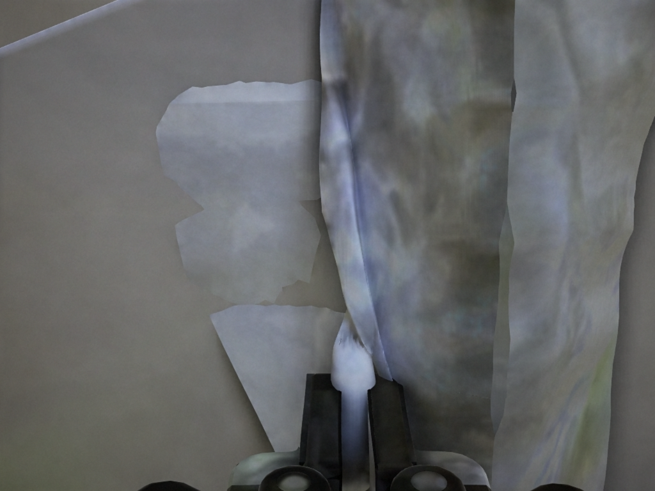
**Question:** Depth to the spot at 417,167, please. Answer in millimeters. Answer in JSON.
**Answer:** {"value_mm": 155}

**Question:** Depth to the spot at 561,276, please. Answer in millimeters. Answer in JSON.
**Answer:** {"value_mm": 146}

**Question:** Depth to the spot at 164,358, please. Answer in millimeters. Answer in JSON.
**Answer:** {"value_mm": 207}

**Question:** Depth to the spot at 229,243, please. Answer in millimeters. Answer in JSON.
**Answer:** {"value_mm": 195}

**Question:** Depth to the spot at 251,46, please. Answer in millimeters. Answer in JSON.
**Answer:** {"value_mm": 180}

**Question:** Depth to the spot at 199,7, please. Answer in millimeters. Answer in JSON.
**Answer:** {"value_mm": 178}

